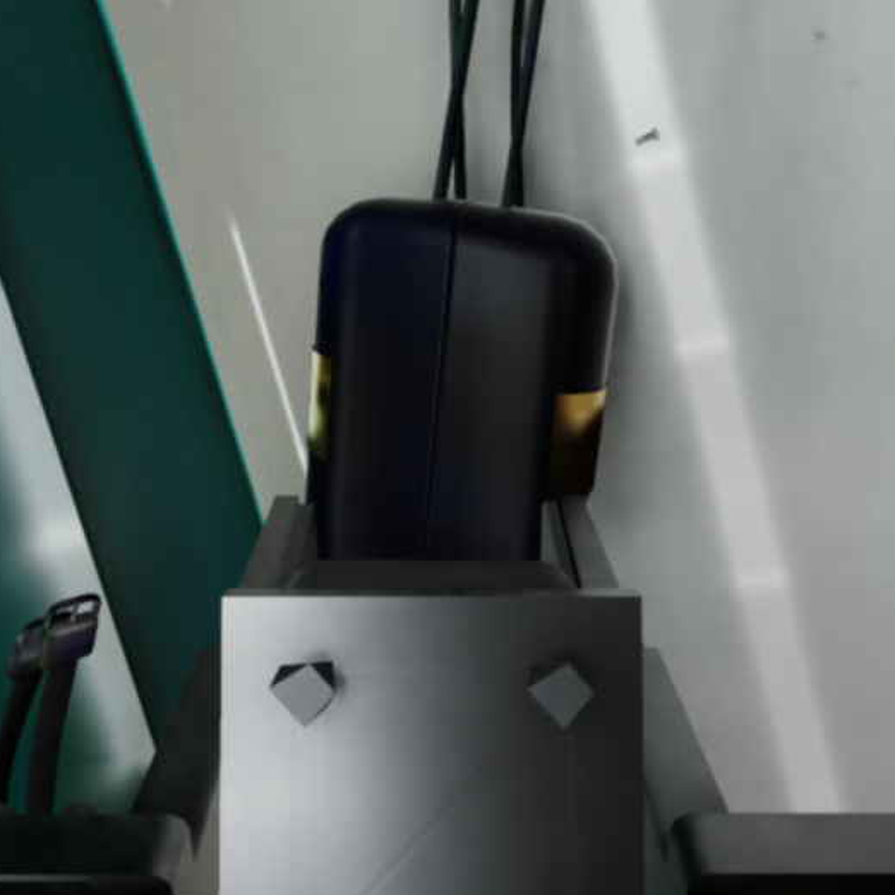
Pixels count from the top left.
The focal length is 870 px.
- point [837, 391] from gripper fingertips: 111 millimetres
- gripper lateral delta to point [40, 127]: left by 112 millimetres
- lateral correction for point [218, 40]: left
